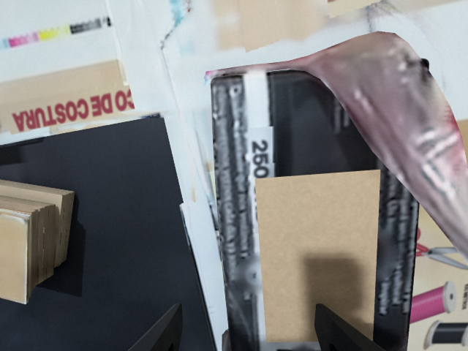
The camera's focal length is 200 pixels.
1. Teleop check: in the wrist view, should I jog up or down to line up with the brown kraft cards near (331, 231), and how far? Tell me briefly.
Target offset 3.6 centimetres up.
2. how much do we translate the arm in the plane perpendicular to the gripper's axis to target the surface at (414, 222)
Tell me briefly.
About 9.0 centimetres right and 4.1 centimetres up.
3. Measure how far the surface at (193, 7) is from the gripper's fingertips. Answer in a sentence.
I'd put it at 20.3 centimetres.
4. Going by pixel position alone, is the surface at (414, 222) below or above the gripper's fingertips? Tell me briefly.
In the photo, the surface at (414, 222) is above the gripper's fingertips.
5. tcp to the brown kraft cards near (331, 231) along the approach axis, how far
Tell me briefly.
About 1.6 centimetres along the axis.
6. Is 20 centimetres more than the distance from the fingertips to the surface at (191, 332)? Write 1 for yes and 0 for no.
1
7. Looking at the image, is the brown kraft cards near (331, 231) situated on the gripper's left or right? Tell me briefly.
right
